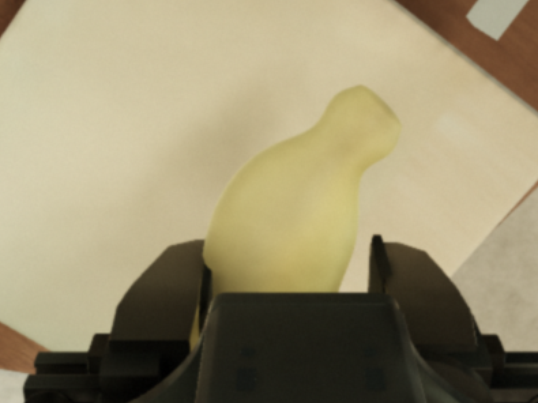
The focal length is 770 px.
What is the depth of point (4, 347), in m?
0.361
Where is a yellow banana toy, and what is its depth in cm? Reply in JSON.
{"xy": [294, 232], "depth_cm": 15.2}
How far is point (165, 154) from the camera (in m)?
0.219
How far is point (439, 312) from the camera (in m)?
0.143
